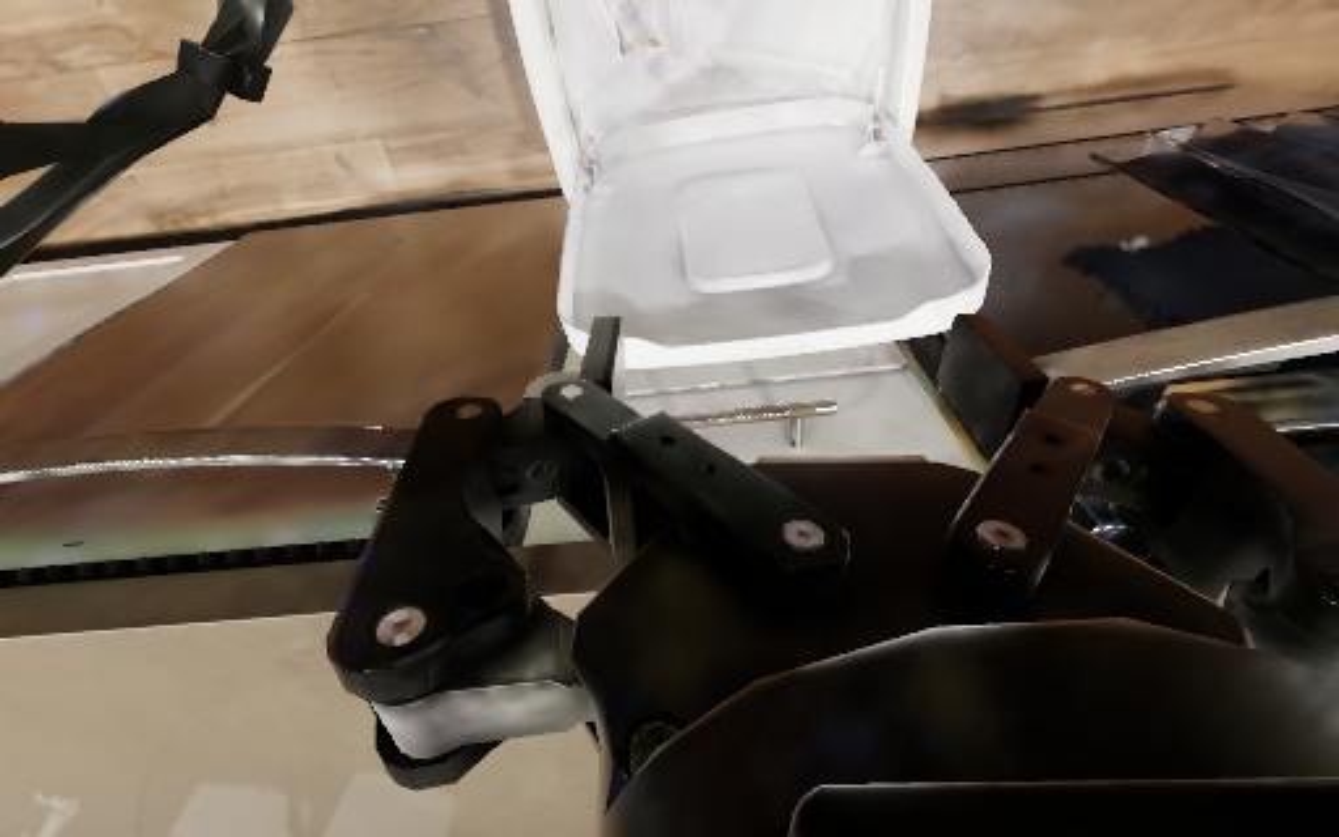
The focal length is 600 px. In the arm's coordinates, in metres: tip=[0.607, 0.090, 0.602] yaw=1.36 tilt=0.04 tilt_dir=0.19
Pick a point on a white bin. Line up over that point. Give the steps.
White bin: at (715, 200)
Going straight down, the gripper lands at: (691, 82)
Offset right in the image ≈ 0.010 m
Offset up in the image ≈ -0.058 m
Image right, in the arm's axes = (cos(yaw), sin(yaw)) = (cos(1.36), sin(1.36)) = (0.209, 0.978)
Image up, in the arm's axes = (-sin(yaw), cos(yaw)) = (-0.978, 0.209)
Move = offset right × image right + offset up × image up = 0.010 × (0.209, 0.978) + (-0.058) × (-0.978, 0.209) = (0.059, -0.002) m
Target = tip + move = (0.607, 0.090) + (0.059, -0.002) = (0.666, 0.088) m
Length of the move = √(0.059² + (-0.002)²) = 0.059 m
Lined up already (within 0.02 m)? 0.059 ≥ 0.02, so no
